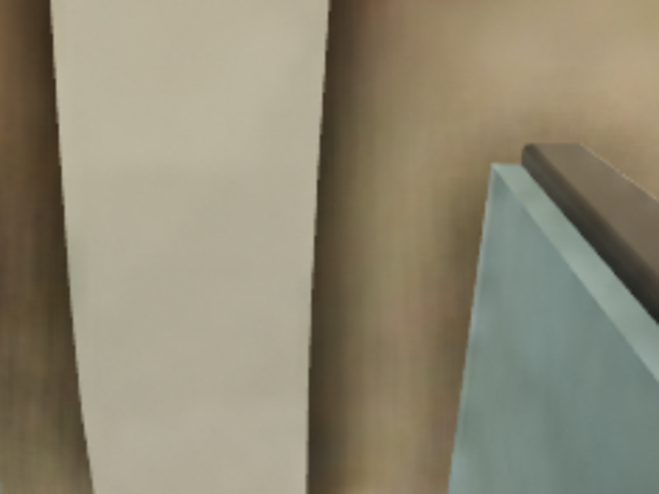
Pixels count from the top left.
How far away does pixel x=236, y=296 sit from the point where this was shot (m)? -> Maybe 0.071 metres.
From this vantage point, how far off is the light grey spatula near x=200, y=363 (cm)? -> Maybe 7.3 centimetres.
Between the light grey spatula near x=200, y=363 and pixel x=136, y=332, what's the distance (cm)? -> The distance is about 0.6 centimetres.
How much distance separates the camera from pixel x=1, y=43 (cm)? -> Its depth is about 7.4 centimetres.
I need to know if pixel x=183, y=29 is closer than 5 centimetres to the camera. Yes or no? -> no
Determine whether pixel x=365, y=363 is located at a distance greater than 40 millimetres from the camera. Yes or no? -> yes
